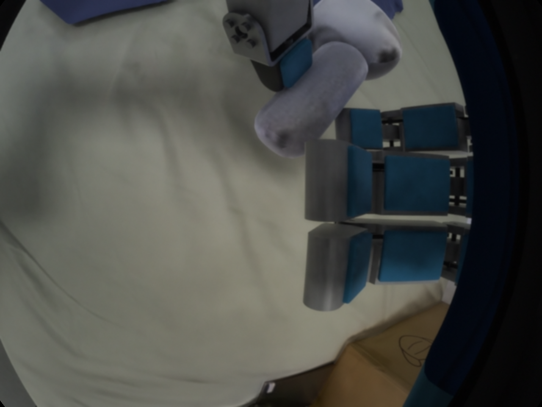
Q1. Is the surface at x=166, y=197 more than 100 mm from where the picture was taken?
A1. Yes.

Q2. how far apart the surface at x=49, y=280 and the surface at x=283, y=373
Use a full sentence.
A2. The segment joining the surface at x=49, y=280 and the surface at x=283, y=373 has a length of 373 mm.

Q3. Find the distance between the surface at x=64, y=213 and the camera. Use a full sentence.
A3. The z-distance from the camera to the surface at x=64, y=213 is 161 mm.

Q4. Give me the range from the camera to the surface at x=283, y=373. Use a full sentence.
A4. Seen from the camera, the surface at x=283, y=373 lies at a depth of 324 mm.

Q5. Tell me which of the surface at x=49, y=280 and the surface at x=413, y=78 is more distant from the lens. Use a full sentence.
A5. Of the surface at x=49, y=280 and the surface at x=413, y=78, the more remote from the camera is the surface at x=413, y=78.

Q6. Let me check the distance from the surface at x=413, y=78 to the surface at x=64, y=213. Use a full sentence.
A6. A straight line from the surface at x=413, y=78 to the surface at x=64, y=213 would be 565 mm long.

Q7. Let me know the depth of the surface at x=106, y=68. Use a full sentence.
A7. From the lens, the surface at x=106, y=68 is about 152 mm away.

